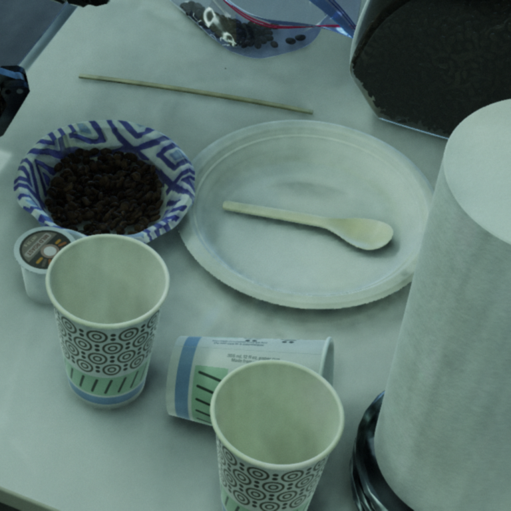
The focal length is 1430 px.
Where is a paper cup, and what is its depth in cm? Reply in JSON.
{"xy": [110, 340], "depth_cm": 101.2}
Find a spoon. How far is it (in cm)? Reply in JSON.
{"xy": [360, 232], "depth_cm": 121.8}
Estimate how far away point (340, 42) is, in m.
1.397
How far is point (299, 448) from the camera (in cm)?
102.1
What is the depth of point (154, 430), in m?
1.078
